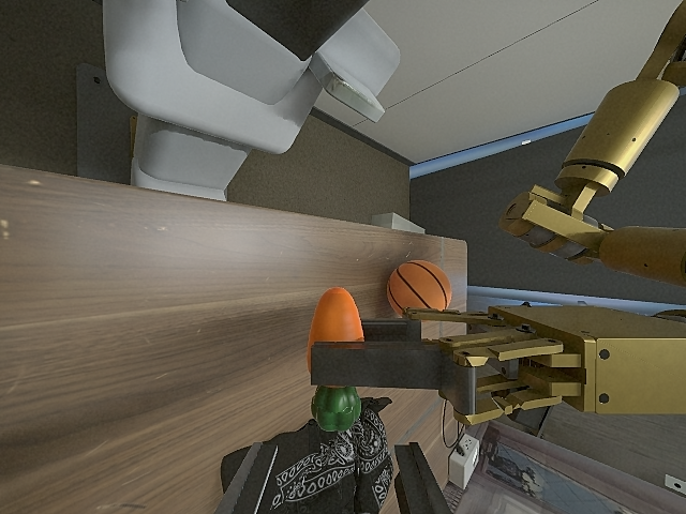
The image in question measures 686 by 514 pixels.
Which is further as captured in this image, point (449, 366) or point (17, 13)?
point (17, 13)

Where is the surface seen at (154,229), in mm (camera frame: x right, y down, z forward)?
(-171, -25, 216)

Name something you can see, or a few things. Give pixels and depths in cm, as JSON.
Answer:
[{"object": "white power strip box", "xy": [460, 474], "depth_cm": 69.1}, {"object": "orange carrot", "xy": [334, 303], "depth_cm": 15.2}]

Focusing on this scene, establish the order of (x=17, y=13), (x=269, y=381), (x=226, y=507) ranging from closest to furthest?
(x=226, y=507) < (x=269, y=381) < (x=17, y=13)

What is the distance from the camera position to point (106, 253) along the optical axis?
0.636ft

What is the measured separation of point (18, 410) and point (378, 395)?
1.480 feet

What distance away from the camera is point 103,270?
0.19m

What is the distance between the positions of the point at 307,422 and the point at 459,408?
30.1 centimetres

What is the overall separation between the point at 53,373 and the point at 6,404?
0.080ft

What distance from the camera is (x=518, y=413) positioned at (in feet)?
0.50

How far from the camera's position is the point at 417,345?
5.41 inches

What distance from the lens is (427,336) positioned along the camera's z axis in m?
0.61

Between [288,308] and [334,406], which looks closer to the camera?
[334,406]

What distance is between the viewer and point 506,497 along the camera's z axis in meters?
0.68

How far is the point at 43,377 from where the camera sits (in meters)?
0.17

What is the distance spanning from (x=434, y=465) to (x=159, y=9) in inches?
41.82

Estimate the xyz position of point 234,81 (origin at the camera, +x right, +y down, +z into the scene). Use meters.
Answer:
(-0.179, -0.288, 0.390)

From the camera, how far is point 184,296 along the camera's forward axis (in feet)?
0.76
